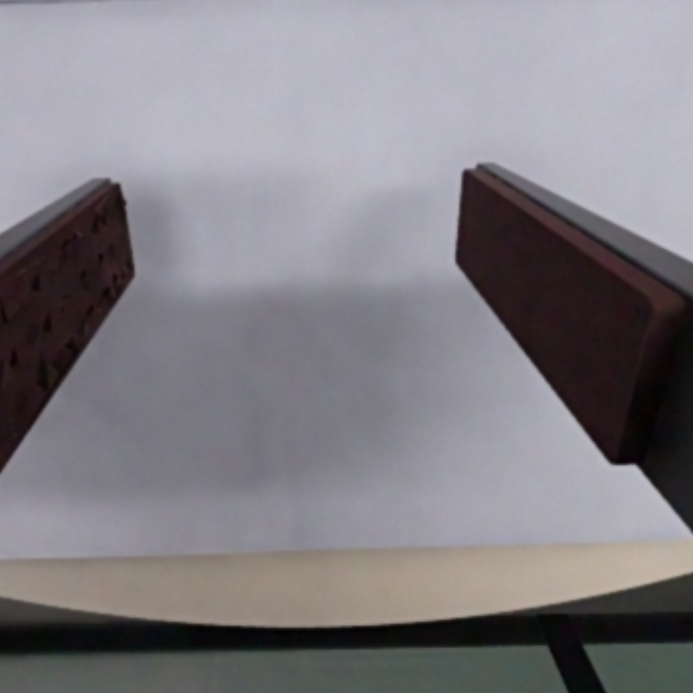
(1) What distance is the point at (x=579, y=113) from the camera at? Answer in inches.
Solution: The depth is 5.1 in.
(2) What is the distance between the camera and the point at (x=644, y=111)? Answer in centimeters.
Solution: Maybe 13.1 cm.
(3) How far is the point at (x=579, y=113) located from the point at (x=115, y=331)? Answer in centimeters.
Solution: I'd say 14.4 cm.
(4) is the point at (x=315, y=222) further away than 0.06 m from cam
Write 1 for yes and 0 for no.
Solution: 1
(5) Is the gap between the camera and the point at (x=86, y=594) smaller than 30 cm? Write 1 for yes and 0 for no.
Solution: 1
